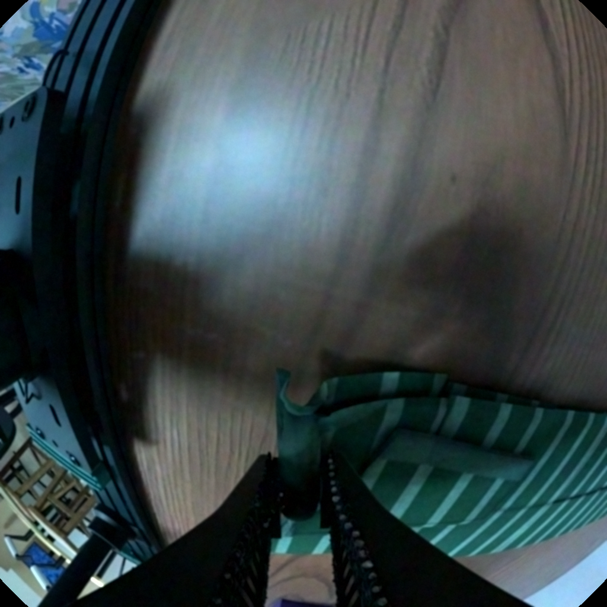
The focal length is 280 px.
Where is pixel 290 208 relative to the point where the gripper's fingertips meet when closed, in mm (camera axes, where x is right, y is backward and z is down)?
(-4, -16, -89)

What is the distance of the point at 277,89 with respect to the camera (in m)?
0.087

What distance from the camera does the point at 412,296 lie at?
0.334ft

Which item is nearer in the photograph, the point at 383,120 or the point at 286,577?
the point at 383,120

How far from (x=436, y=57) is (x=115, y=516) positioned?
1.293 feet

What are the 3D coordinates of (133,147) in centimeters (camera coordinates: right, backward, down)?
(-7.9, -10.0, -7.2)

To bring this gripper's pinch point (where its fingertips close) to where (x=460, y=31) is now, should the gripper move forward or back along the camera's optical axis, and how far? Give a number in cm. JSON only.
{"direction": "back", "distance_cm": 1.8}

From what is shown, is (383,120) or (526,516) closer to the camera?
(383,120)

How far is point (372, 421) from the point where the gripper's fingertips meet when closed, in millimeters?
29

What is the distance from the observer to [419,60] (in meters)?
0.075

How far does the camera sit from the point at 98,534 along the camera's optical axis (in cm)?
14.9

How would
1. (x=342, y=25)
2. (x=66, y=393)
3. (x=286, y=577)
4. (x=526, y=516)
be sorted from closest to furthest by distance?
(x=342, y=25) < (x=66, y=393) < (x=526, y=516) < (x=286, y=577)

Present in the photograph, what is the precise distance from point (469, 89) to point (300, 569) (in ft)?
1.170

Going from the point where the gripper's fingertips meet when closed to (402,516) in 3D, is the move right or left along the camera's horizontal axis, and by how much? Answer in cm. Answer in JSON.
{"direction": "right", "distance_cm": 5.1}

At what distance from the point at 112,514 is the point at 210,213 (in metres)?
0.288

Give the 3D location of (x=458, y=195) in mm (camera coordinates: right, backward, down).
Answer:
(57, -89, -40)

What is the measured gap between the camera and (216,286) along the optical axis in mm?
112

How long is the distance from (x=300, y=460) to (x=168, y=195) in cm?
11.1

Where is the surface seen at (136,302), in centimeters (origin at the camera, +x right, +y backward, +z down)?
(-8.1, -12.1, 0.0)

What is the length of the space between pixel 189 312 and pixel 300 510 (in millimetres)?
90

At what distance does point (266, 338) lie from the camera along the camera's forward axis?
0.378 feet

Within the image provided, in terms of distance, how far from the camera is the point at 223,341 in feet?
0.389

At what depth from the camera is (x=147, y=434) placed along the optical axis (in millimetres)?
148

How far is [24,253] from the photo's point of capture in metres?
0.072

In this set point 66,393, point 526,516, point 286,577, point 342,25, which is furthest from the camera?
point 286,577

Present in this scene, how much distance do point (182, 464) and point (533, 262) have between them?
0.220m

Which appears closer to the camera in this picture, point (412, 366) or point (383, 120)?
point (383, 120)
